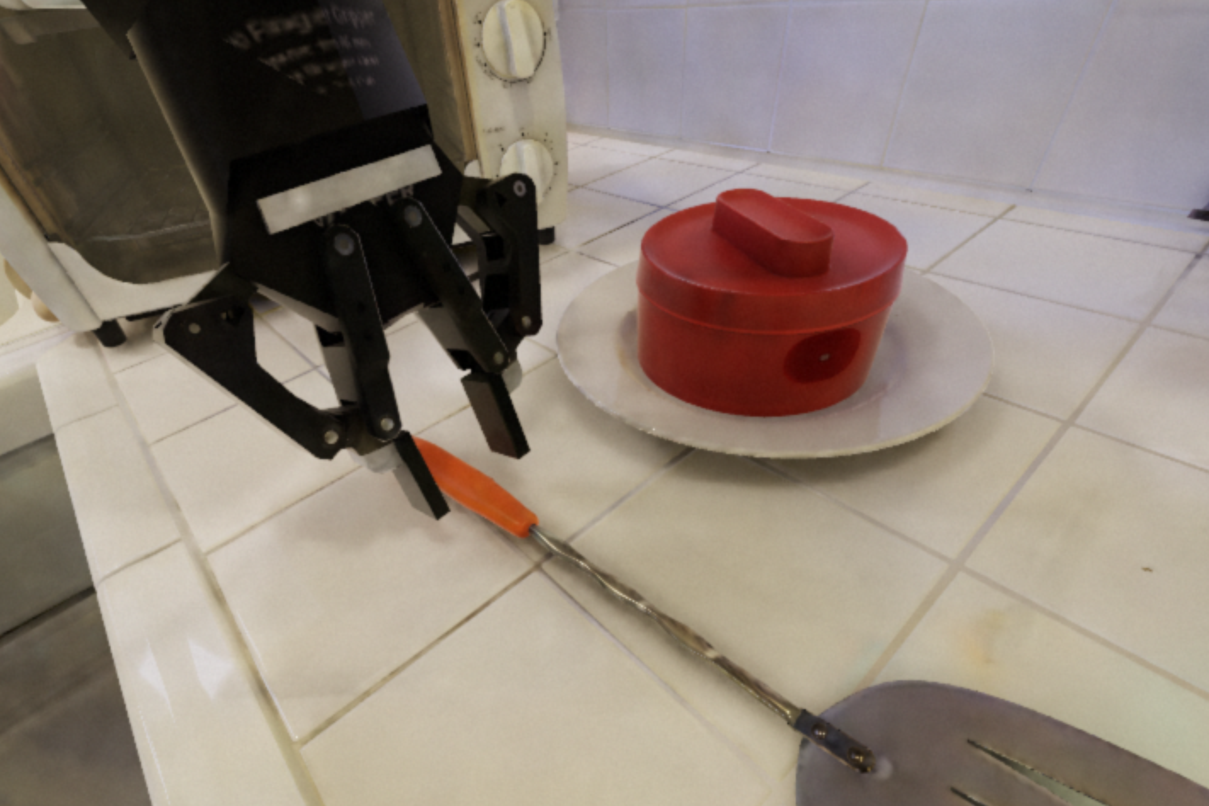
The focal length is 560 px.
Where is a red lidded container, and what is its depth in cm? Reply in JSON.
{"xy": [817, 293], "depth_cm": 22.2}
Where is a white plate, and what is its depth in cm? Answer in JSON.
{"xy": [932, 373], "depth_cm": 25.7}
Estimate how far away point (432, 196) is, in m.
0.191
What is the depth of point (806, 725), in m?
0.167
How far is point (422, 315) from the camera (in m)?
0.216
